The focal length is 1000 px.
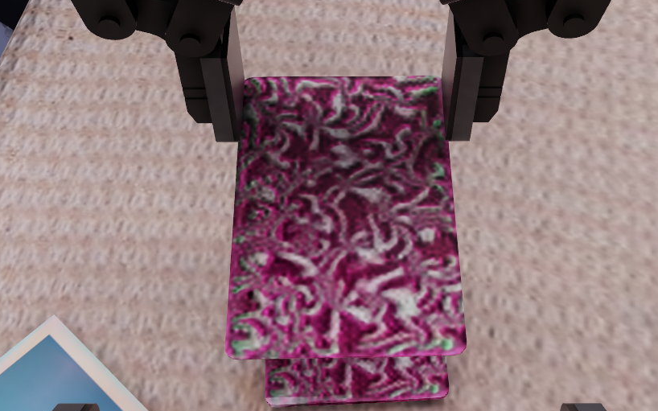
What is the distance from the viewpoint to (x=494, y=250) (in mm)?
341

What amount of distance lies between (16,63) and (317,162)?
17.8 centimetres

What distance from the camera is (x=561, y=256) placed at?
0.339 meters

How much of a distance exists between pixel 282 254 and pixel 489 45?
0.072m

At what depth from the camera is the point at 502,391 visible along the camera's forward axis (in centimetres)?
31.4

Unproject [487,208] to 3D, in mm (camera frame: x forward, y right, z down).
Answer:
(351, 56, 1)

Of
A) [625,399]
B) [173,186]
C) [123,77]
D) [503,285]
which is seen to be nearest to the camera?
[625,399]

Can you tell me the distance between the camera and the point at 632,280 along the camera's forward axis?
0.334 metres

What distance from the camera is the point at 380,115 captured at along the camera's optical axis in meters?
0.275

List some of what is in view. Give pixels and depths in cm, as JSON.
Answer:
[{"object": "magenta patterned card deck", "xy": [376, 274], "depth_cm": 24.6}]

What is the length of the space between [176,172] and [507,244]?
121mm

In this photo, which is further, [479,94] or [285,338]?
[479,94]

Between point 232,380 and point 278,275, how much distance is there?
0.269ft

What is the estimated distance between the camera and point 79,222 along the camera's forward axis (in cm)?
35.1

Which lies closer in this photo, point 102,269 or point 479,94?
point 479,94

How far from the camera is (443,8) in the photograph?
403 mm

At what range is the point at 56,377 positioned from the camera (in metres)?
0.316

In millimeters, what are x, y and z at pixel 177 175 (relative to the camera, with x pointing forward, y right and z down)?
(361, -55, -11)
